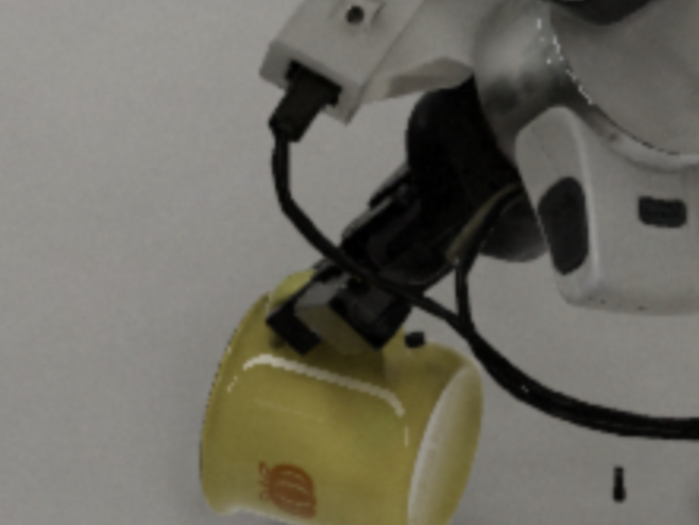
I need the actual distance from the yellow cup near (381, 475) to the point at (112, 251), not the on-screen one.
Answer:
My estimate is 1.0 feet.
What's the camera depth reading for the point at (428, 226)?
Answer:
4.5 feet from the camera.
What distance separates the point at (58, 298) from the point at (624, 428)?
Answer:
~1.5 feet
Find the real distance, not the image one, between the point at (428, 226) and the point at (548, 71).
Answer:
Roughly 0.3 feet in a straight line.
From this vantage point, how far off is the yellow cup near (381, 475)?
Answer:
Estimated at 4.8 feet.
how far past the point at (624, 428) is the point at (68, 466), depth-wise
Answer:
Looks like 1.1 feet.
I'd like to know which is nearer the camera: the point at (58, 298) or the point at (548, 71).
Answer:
Pretty sure it's the point at (548, 71).
